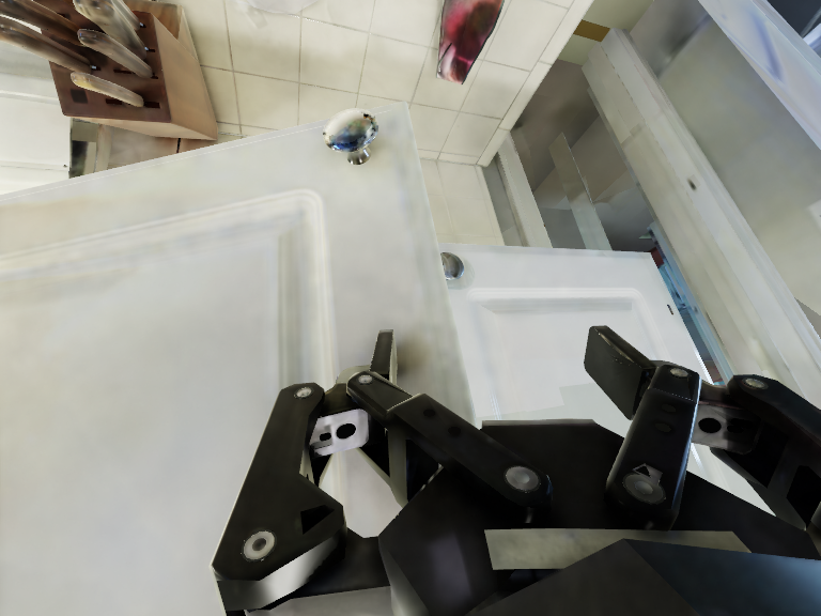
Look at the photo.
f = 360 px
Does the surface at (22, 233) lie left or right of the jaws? left
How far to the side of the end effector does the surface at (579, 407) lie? right by 0.133 m
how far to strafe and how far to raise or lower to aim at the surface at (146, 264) left by 0.187 m, up by 0.023 m
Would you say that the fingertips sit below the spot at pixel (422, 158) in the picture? yes
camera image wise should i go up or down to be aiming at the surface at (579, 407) down
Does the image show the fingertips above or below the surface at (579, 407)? above
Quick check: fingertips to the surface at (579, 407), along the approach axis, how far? 0.140 m
